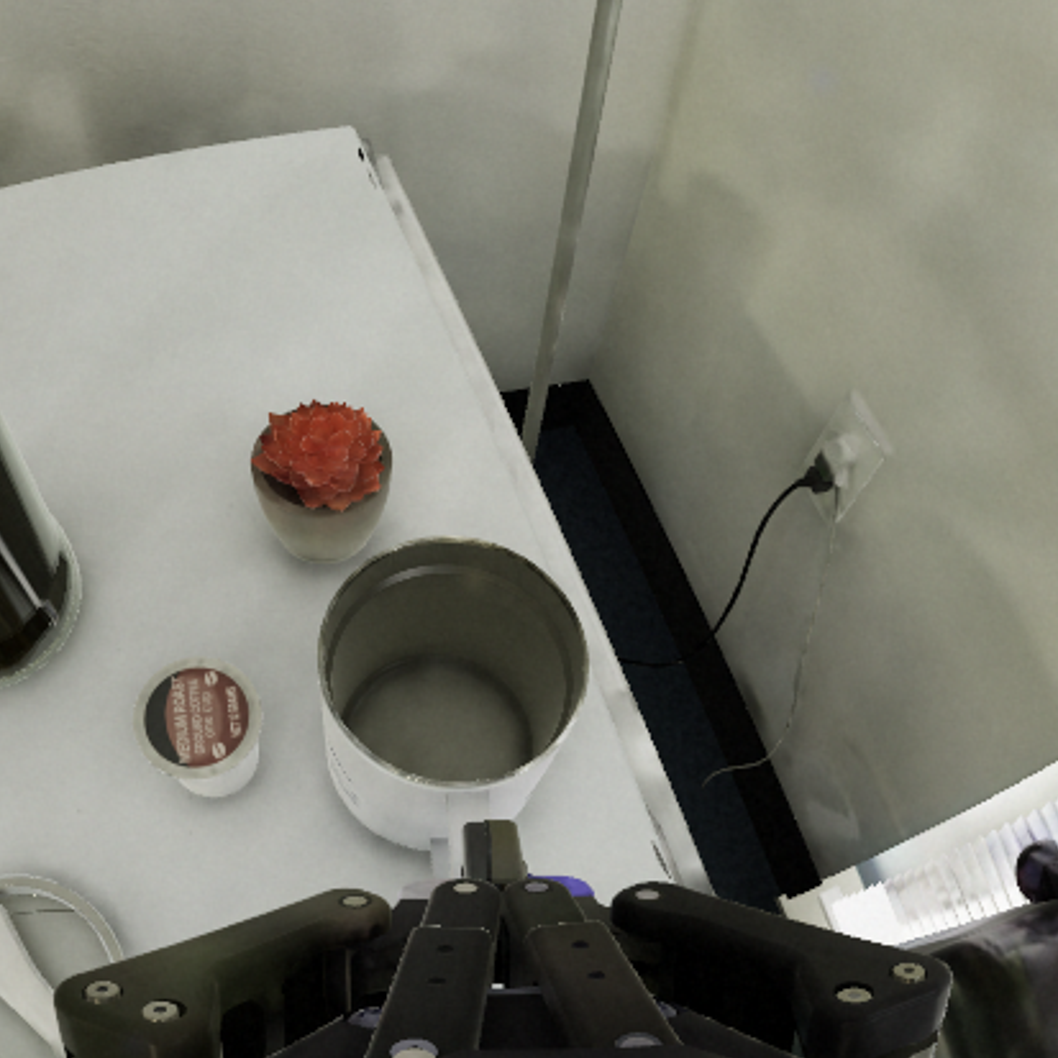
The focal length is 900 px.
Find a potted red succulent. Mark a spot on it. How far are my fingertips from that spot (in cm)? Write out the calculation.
Where the fingertips would meet: at (490, 863), depth ~ 19.0 cm
Potted red succulent: at (313, 464), depth ~ 36.1 cm
Forward = object depth - fingertip depth = 36.1 - 19.0 = 17.1 cm
Right of the fingertips ~ -6.5 cm
Down from the fingertips ~ -10.0 cm
Total distance = sqrt(forward**2 + right**2 + down**2) = sqrt(17.1**2 + (-6.5)**2 + (-10.0)**2) = 20.8 cm
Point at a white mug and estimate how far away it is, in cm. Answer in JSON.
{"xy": [403, 641], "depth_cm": 36.7}
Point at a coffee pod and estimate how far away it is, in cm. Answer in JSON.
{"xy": [203, 728], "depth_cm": 31.8}
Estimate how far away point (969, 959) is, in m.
0.511
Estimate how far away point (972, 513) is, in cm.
61.6
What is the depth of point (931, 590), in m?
0.678
